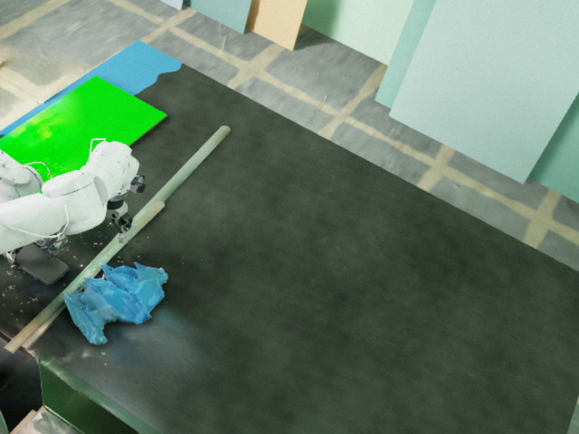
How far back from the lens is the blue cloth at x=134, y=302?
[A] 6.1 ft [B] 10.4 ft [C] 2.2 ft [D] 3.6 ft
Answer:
[A]
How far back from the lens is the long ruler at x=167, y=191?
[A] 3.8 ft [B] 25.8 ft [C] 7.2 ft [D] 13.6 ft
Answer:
[C]
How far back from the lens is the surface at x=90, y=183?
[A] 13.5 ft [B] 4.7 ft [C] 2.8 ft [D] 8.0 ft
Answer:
[B]
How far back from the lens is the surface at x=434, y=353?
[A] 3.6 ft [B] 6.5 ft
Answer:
[B]
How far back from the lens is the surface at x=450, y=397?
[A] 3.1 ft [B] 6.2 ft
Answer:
[B]
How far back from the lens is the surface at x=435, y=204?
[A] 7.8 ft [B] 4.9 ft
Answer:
[A]
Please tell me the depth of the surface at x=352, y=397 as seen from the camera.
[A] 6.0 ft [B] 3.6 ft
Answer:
[A]
